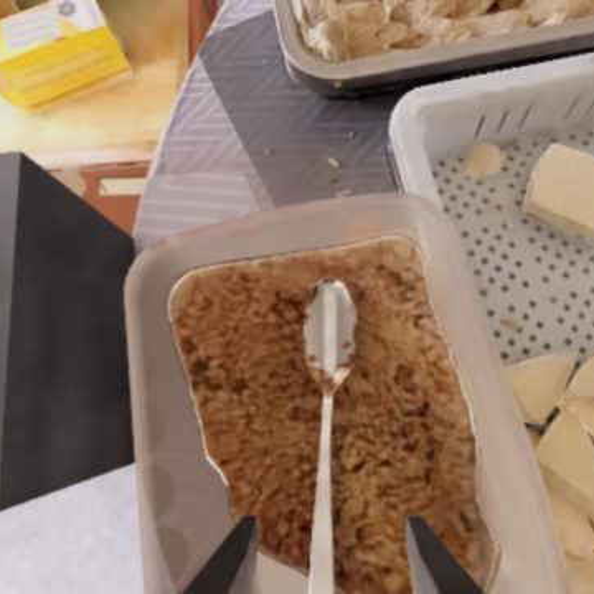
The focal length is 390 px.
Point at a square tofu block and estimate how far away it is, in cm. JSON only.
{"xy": [588, 197], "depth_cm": 24.1}
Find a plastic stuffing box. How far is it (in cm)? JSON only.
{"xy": [202, 513], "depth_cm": 17.7}
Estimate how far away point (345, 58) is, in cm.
25.3
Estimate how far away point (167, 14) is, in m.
0.483
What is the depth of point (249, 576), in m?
0.103
